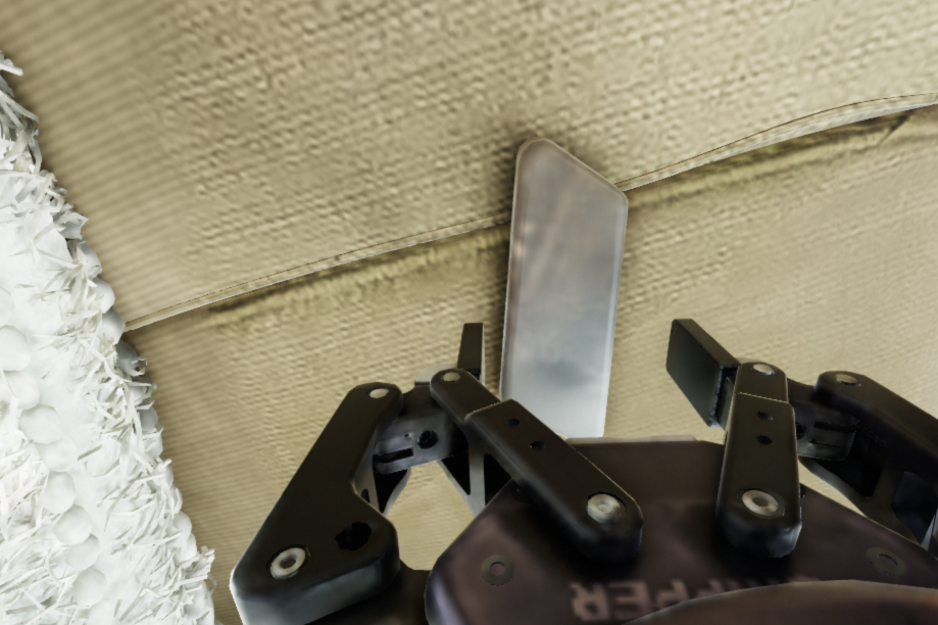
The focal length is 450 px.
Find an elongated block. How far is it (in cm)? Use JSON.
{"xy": [560, 349], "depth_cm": 19.0}
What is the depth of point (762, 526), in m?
0.069
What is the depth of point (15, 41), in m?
0.147
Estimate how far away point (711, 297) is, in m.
0.197
